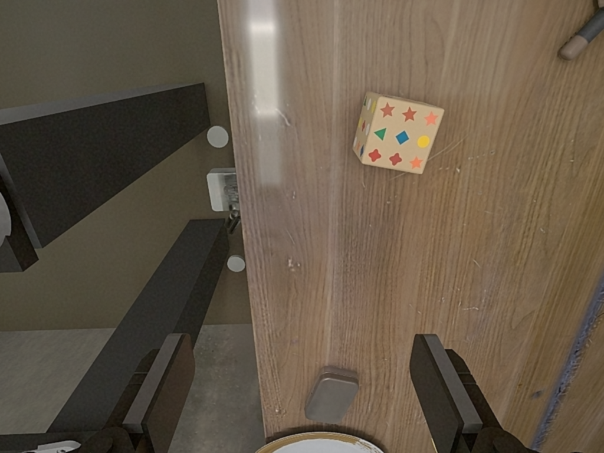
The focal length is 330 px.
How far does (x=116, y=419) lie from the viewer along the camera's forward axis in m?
0.096

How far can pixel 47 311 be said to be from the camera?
152.4 centimetres

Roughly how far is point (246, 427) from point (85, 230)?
984mm

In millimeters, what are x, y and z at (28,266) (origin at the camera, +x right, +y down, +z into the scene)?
(-317, 46, 385)

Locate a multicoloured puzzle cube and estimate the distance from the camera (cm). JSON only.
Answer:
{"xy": [406, 127], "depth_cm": 28.0}

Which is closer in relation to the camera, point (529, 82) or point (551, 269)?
point (529, 82)

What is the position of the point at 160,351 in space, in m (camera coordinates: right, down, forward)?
(-0.048, 0.043, 0.114)

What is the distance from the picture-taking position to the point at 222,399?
1236 mm

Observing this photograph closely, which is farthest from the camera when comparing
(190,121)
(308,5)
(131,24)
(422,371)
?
(131,24)

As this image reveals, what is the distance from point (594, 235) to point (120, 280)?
157.5 cm

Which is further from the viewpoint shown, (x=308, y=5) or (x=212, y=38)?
(x=212, y=38)

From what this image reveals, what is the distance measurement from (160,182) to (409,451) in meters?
1.143

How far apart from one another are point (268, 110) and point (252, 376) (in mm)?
1231

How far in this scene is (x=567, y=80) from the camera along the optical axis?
0.320 meters

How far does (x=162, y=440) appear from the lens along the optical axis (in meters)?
0.101

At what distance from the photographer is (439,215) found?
38.1 centimetres

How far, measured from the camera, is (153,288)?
92.1 centimetres

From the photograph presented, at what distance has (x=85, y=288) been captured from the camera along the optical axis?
147.0 centimetres
